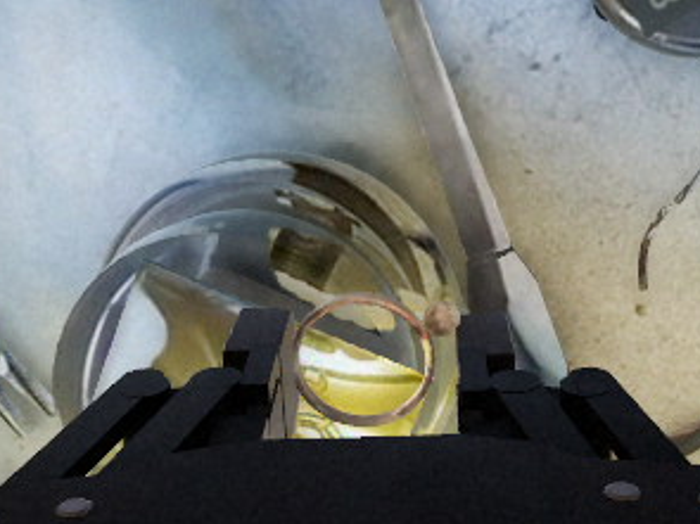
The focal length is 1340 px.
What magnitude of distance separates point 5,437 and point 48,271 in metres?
0.066

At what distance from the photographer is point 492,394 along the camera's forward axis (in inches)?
7.22

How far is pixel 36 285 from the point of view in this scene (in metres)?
0.465

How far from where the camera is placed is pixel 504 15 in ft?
1.331

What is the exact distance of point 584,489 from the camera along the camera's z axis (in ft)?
0.484

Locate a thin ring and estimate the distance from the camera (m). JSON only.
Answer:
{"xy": [435, 314], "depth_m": 0.204}

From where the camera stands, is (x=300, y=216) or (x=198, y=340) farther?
(x=300, y=216)

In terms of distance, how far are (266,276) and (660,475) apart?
216mm

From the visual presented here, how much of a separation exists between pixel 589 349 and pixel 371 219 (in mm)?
92

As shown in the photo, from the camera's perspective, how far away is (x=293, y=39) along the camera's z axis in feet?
1.382

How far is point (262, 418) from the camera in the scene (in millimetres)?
179

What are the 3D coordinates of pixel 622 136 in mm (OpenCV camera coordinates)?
(84, -39, 410)

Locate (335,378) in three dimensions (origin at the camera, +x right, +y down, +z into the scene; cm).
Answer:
(-0.3, 2.8, 32.7)

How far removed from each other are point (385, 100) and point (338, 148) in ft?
0.073

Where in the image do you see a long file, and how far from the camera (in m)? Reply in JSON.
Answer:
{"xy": [409, 34], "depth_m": 0.409}

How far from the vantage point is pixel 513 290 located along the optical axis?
413mm

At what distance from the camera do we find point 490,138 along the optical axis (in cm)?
41.8
